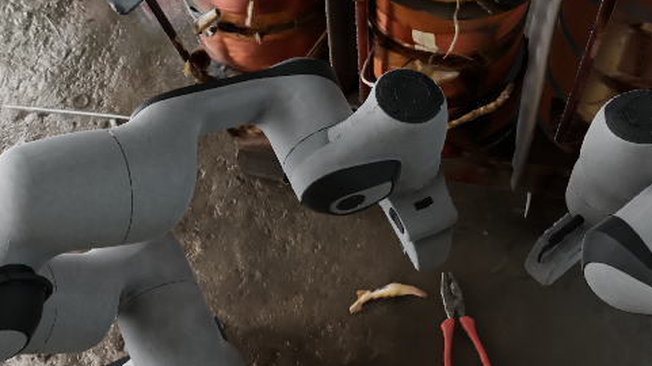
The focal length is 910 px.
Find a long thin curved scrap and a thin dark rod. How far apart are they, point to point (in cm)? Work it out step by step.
Long thin curved scrap: at (388, 292), depth ≈ 144.3 cm
Thin dark rod: at (197, 76), depth ≈ 133.3 cm
Offset across the image ≈ 44.4 cm
Depth offset = 144.3 − 133.3 = 11.0 cm
Straight-line distance = √(offset across the image² + depth offset²) = √(44.4² + 11.0²) = 45.7 cm
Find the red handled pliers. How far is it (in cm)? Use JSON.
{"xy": [449, 308], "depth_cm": 141.2}
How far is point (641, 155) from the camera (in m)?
0.864
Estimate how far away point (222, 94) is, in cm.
93.1
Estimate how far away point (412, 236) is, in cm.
101.5
